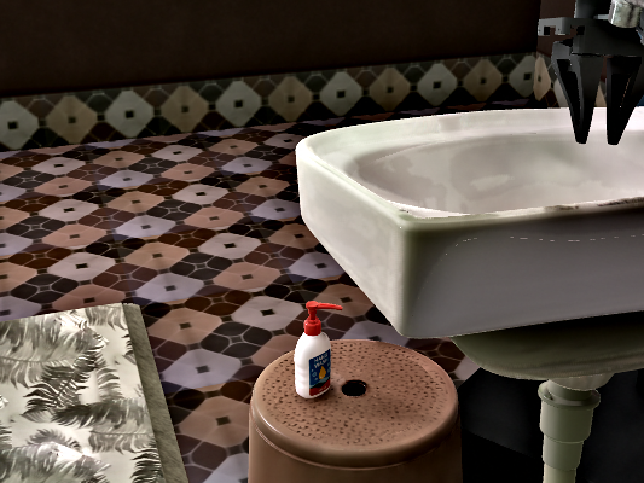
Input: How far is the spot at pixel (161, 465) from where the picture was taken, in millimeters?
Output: about 1725 millimetres
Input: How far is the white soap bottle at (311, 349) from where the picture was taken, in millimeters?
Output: about 1310 millimetres
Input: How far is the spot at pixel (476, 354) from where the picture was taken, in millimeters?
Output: about 666 millimetres
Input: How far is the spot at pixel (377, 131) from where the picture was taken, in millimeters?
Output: about 839 millimetres
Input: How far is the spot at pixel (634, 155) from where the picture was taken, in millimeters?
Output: about 885 millimetres
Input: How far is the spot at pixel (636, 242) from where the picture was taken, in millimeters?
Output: about 623 millimetres
